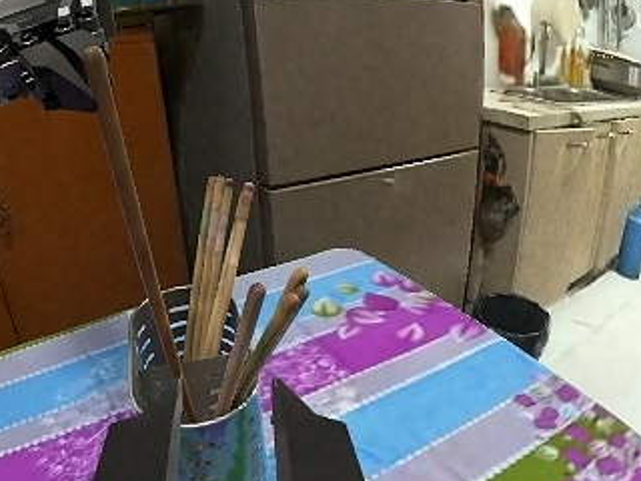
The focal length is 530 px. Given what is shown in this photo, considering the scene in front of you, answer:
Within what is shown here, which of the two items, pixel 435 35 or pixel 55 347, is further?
pixel 435 35

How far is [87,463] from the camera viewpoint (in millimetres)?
390

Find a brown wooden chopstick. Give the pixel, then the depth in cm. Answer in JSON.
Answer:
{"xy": [115, 155], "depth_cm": 17.7}

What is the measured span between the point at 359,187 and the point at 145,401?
779 millimetres

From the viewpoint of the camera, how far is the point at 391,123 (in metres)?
1.041

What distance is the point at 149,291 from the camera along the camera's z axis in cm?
22.3

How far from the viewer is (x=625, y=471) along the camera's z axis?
0.375m

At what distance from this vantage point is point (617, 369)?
1665 mm

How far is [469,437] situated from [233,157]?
2.533 ft

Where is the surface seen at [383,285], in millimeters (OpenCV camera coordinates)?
(80, 55, 667)

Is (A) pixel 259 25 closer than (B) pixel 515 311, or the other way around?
(A) pixel 259 25

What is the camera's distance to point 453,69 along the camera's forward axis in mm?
1105

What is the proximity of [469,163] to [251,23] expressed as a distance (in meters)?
0.625

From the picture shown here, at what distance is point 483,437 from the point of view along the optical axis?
16.63 inches

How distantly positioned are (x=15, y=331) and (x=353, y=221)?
733 mm

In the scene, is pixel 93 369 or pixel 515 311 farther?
pixel 515 311

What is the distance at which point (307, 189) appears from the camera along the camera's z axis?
985mm

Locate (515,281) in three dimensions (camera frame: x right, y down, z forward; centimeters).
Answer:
(66.7, 11.9, 173.8)
